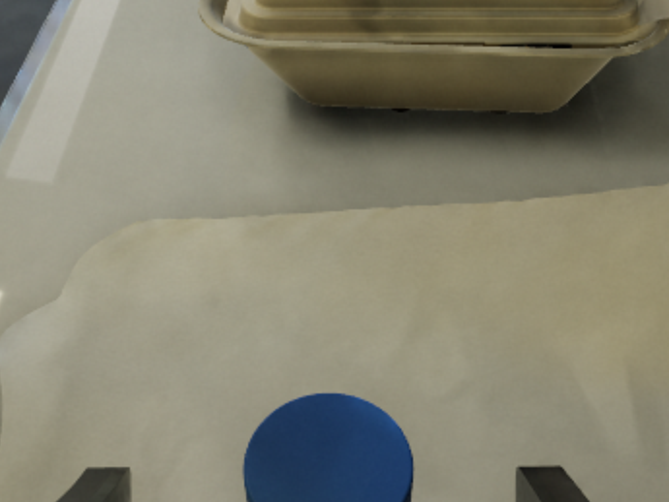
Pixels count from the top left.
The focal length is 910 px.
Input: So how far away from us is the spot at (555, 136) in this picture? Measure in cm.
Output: 31.3 cm
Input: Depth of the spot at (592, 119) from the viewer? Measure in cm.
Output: 31.9 cm
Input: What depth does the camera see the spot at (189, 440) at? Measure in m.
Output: 0.228 m
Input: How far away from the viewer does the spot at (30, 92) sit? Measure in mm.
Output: 334 mm
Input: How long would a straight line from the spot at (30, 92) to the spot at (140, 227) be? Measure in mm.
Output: 94 mm
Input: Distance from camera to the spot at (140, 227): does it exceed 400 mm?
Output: no
